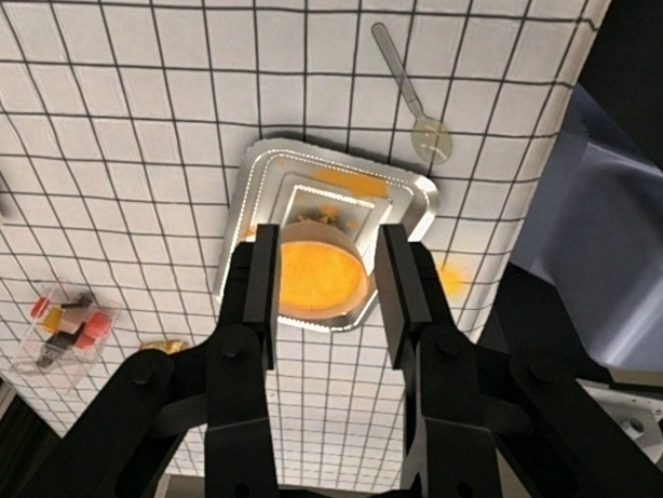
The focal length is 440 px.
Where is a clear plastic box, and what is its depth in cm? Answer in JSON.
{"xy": [64, 331], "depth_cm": 50.3}
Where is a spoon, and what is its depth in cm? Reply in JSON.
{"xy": [437, 142], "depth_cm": 37.4}
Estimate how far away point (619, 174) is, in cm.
52.1
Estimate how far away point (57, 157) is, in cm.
41.6
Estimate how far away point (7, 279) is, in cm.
55.0
